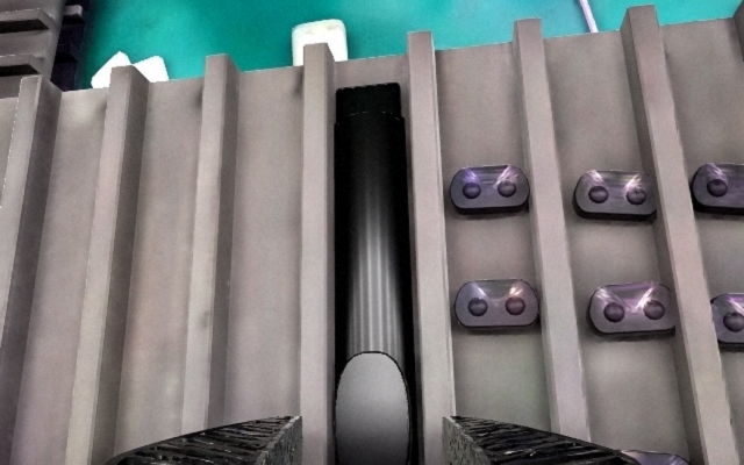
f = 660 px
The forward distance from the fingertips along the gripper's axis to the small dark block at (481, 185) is 3.1 centimetres.
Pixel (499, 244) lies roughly 6.4 centimetres from the fingertips.
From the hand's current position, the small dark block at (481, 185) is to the right.
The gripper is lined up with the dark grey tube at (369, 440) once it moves 0.1 centimetres to the left and 0.4 centimetres down.
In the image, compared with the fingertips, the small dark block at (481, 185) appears higher.
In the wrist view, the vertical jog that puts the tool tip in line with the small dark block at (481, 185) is 6.1 centimetres up.
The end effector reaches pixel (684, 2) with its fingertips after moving 19.8 centimetres to the right, 17.8 centimetres up and 27.1 centimetres forward.
